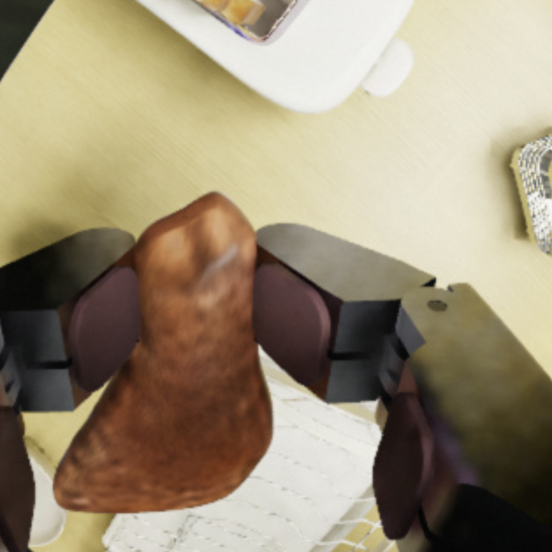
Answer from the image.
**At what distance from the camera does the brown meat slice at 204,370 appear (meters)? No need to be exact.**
0.16 metres

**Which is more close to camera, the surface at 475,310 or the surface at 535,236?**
the surface at 475,310

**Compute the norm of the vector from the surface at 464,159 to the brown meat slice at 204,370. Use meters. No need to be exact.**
0.37 metres

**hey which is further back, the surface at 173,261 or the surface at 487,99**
the surface at 487,99

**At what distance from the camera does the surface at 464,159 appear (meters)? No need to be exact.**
0.45 metres

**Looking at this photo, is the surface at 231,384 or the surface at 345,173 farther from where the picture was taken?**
the surface at 345,173

